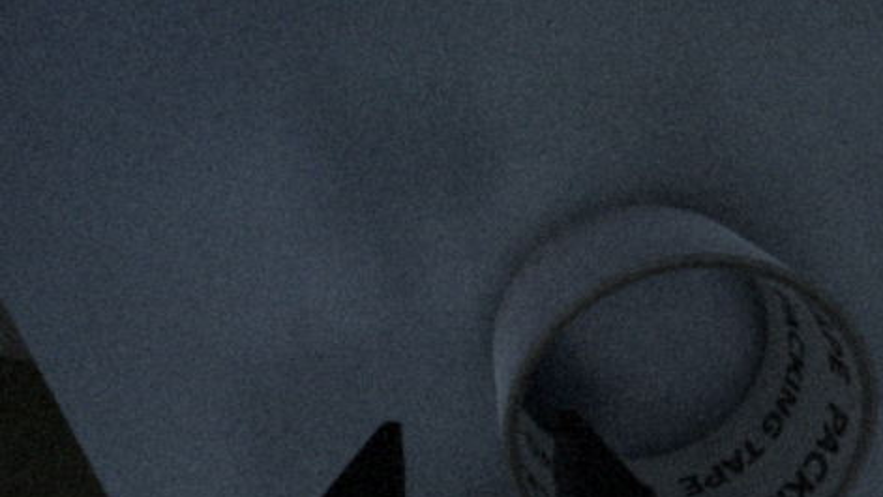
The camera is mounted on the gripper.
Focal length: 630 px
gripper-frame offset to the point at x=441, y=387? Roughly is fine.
Using the gripper's own axes, the move from the fingertips to the point at x=441, y=387 is 1 centimeter left, 4 centimeters down and 6 centimeters forward.
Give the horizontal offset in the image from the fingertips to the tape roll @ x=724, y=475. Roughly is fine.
Right by 7 centimeters.
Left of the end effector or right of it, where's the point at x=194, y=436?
Left.
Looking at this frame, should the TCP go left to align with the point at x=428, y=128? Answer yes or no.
Yes.
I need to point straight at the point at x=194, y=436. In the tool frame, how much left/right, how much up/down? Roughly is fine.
Move the gripper 8 centimeters left and 6 centimeters down.
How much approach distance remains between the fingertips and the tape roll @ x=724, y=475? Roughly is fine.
4 centimeters.
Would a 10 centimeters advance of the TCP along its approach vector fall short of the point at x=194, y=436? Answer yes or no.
No.
